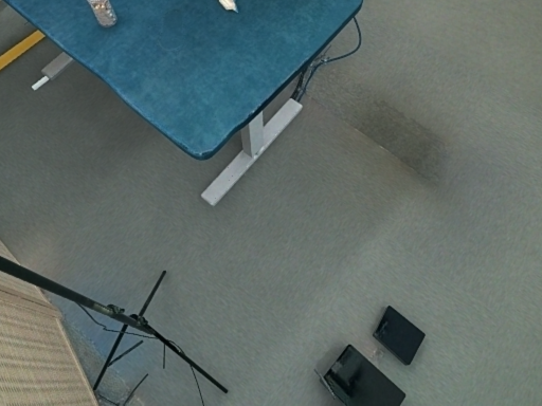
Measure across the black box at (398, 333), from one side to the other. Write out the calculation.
True span: about 12.5 cm
Edge pixels: (387, 348), (409, 321)
Span in pixels = sqrt((409 - 387)^2 + (348 - 321)^2) = 35 px
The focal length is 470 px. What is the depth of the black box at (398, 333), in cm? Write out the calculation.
Distance from the camera = focal length * true span / span in pixels = 470 * 12.5 / 35 = 167.9 cm
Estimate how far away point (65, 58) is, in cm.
219.0
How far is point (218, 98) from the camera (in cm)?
121.7
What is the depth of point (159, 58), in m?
1.276
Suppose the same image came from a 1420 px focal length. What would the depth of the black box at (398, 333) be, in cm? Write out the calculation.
Distance from the camera = focal length * true span / span in pixels = 1420 * 12.5 / 35 = 507.1 cm
